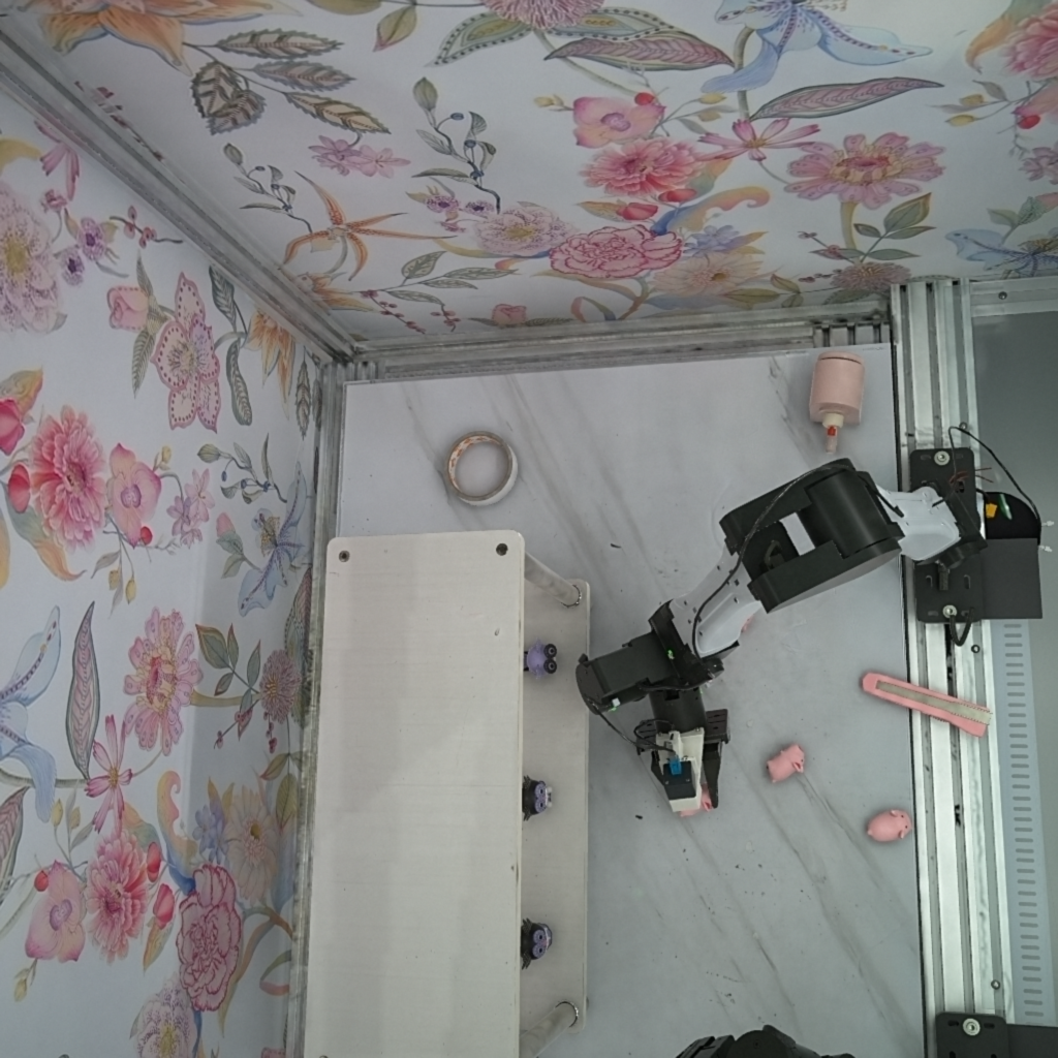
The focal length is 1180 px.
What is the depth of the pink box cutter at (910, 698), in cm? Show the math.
Actual size ~ 14.0 cm
Edges: (861, 682), (989, 724)
Size in the image = sqrt((989 - 861)**2 + (724 - 682)**2) = 135 px
Depth = focal length * actual size / size in the image = 1180 * 14.0 / 135 = 122.4 cm
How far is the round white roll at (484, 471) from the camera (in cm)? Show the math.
Actual size ~ 9.5 cm
Edges: (454, 442), (507, 494)
Size in the image = sqrt((507 - 454)**2 + (494 - 442)**2) = 74 px
Depth = focal length * actual size / size in the image = 1180 * 9.5 / 74 = 151.5 cm
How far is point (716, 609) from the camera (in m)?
1.084
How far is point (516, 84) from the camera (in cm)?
103.4
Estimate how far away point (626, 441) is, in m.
1.461
